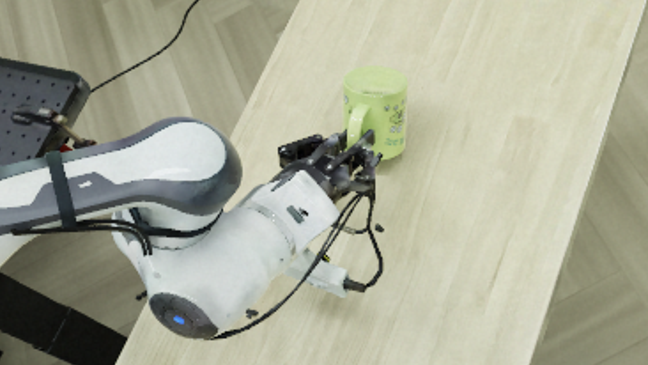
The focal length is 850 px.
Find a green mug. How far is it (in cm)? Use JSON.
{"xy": [372, 100], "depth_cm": 105.2}
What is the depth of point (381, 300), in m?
1.053
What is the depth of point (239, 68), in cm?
221.5
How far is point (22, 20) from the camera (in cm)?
253.8
